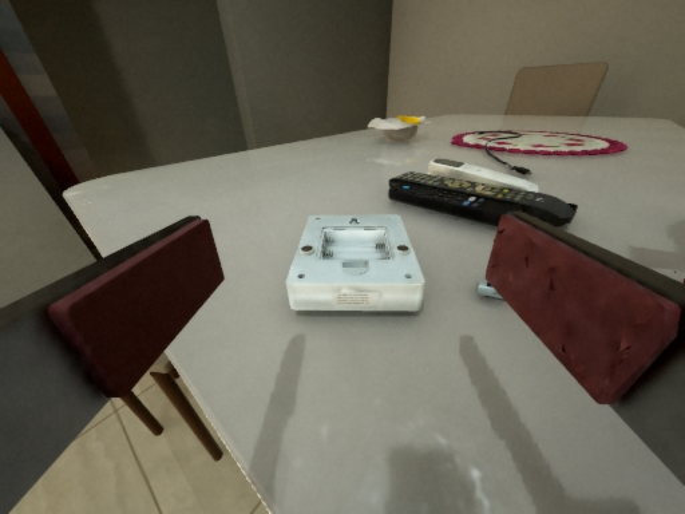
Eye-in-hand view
[INFO] the large black remote located at (549, 213)/the crocheted table mat located at (567, 145) farther from lens: crocheted table mat
[INFO] measured depth of the spot at (79, 162) (m): 1.278
[INFO] the small bowl located at (396, 135) vs the white thermometer located at (434, 167) closest: white thermometer
[INFO] far object the black cable located at (522, 170) vs the white paper napkin located at (375, 122): white paper napkin
[INFO] range the black cable located at (522, 170) to the small bowl located at (396, 135) (m): 0.365
[INFO] depth at the small black remote located at (442, 201) (m): 0.276
[INFO] far object the spot at (428, 483) vs the spot at (26, 264): spot at (26, 264)
[INFO] larger camera distance the spot at (0, 161) or the spot at (348, 447): spot at (0, 161)
